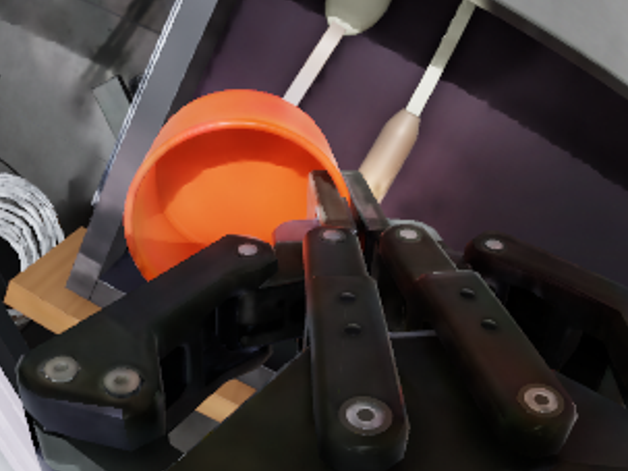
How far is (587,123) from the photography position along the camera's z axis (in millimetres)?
374

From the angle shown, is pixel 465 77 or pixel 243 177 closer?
pixel 243 177

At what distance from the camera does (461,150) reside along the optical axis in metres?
0.385

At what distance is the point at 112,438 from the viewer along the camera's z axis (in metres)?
0.081

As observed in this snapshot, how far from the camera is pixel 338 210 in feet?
0.475

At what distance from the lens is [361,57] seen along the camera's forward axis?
1.213 ft

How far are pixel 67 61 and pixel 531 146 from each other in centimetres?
106.4

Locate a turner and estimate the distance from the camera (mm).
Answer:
[386,160], 367 mm

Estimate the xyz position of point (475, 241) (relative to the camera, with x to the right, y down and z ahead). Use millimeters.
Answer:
(35, 2, 128)

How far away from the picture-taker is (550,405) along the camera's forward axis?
7.7cm

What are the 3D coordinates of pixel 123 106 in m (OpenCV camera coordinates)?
(-0.359, -0.243, 1.084)

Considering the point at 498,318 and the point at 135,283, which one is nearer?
the point at 498,318

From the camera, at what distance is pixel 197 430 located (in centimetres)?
143.7

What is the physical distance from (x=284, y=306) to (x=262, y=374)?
0.278m

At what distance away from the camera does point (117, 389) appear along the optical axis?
80 millimetres

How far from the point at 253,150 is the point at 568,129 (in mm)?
278

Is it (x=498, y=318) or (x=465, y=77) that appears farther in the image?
(x=465, y=77)

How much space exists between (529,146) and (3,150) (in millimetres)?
1204
